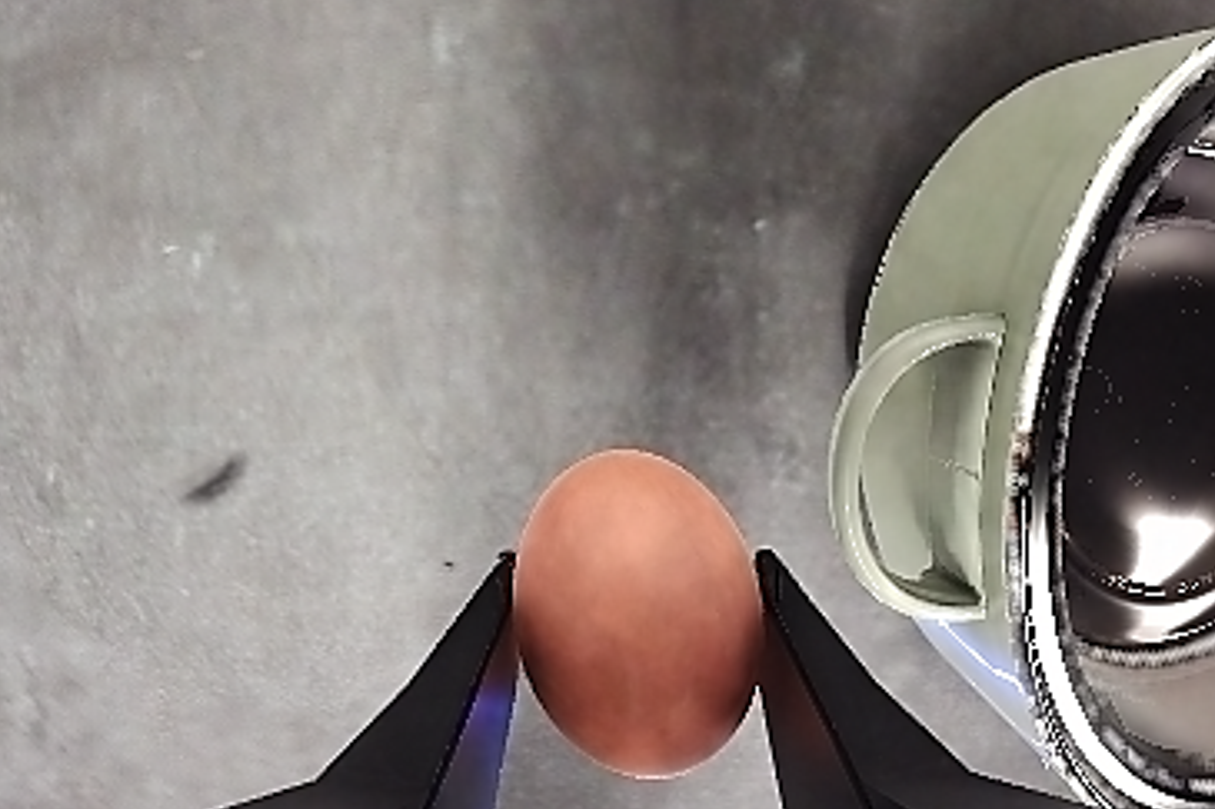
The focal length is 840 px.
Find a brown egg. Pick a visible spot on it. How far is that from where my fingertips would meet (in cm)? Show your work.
Where the fingertips would meet: at (637, 575), depth ≈ 15.3 cm
Brown egg: at (627, 580), depth ≈ 12.0 cm
Ahead = object depth - fingertip depth = 12.0 - 15.3 = -3.3 cm
Right of the fingertips ≈ -0.2 cm
Down from the fingertips ≈ -0.3 cm
Straight-line distance = sqrt(ahead^2 + right^2 + down^2) = sqrt((-3.3)^2 + (-0.2)^2 + (-0.3)^2) = 3.3 cm
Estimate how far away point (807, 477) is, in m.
0.30
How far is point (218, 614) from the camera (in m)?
0.31
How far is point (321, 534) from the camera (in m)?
0.30
